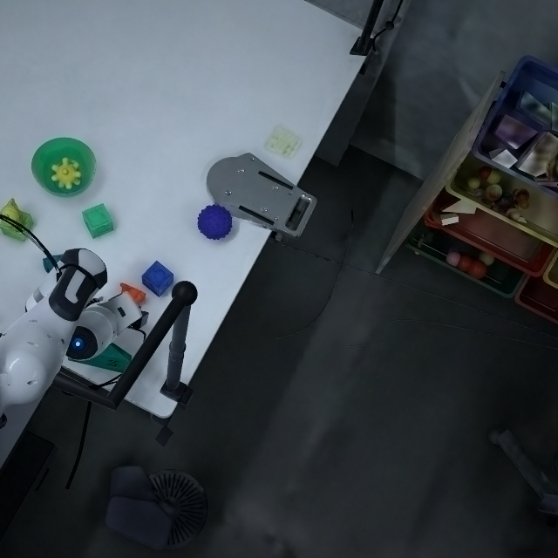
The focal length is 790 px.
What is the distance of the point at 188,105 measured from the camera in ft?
6.804

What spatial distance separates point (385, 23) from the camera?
2.113m

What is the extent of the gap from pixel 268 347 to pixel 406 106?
923 mm

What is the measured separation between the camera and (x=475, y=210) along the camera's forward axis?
2.500m

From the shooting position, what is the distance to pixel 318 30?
221.3 centimetres

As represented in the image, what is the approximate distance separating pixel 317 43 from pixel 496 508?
5.154ft

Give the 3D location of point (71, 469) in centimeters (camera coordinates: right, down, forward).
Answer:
(-63.7, 58.6, 243.3)

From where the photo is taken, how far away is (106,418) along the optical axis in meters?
2.499

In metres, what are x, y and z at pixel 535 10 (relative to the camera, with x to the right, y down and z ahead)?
(0.667, -0.696, 2.053)

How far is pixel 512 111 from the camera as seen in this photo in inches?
83.06

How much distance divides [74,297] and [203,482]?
1.245m

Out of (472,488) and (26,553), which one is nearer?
(26,553)

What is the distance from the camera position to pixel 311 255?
2781 mm

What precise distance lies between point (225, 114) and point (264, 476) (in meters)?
1.144

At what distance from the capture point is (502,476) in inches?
102.77

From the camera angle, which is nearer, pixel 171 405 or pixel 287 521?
pixel 171 405

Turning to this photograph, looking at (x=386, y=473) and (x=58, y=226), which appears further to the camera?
(x=386, y=473)
